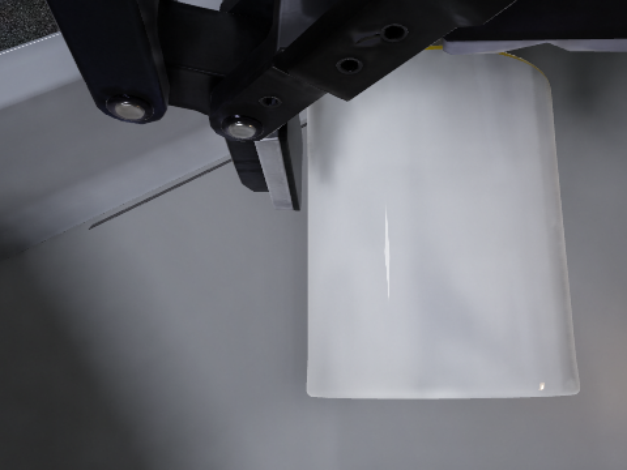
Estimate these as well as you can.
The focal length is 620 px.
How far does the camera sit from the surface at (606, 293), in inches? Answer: approximately 10.6 in
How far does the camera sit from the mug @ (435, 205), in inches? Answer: approximately 6.4 in
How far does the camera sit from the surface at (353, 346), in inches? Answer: approximately 6.5 in
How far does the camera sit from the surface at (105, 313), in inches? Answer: approximately 8.1 in
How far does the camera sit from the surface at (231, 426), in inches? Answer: approximately 8.2 in
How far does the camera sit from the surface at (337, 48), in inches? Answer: approximately 3.3 in
